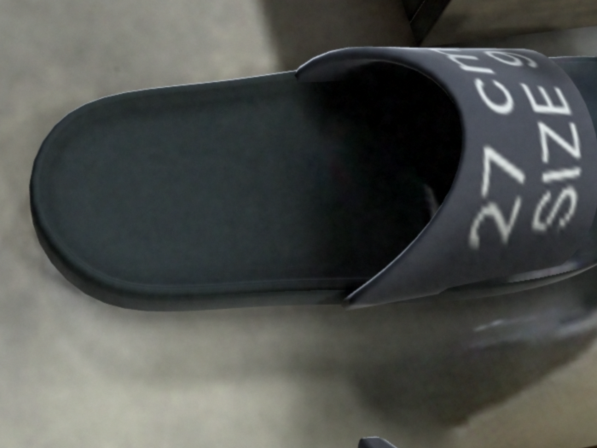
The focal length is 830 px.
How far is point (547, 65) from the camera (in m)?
0.316
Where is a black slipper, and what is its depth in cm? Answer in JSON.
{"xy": [304, 222], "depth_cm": 32.0}
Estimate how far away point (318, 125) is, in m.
0.332
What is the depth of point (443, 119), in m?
0.342
